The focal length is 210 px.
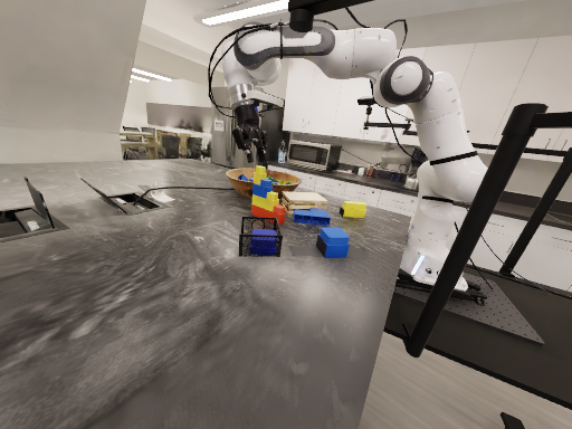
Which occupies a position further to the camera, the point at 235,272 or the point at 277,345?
the point at 235,272

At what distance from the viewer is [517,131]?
339 millimetres

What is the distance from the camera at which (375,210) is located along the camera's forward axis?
3.238ft

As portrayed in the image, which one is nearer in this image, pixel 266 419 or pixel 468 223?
pixel 266 419

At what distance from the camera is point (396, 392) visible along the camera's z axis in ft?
3.80

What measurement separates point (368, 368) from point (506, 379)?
0.46 m

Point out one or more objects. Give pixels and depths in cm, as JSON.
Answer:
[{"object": "dark flat panel", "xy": [50, 221], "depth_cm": 50.4}, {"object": "blue toy brick", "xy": [339, 239], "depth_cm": 52.5}, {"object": "yellow toy brick", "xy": [268, 201], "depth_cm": 69.3}]

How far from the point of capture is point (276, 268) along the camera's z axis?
1.539 ft

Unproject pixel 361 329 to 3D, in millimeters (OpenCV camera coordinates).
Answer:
(124, 189, 343)

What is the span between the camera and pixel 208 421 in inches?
8.39

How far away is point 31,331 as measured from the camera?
0.906 feet

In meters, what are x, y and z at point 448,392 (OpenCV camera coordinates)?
(0.930, 1.020, 1.192)

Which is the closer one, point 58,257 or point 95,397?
point 95,397

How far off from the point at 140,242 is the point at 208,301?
0.885ft

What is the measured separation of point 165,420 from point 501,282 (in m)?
1.18

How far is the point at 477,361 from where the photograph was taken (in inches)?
19.56

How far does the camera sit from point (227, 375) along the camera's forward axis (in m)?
0.26

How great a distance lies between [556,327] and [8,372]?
1.22 meters
